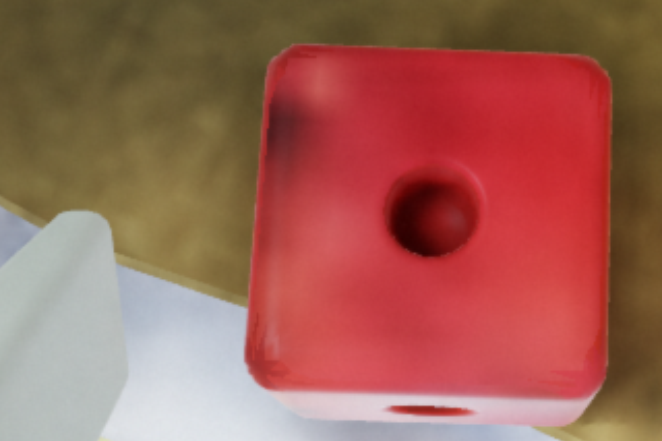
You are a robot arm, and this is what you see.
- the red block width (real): 3 cm
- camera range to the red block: 14 cm
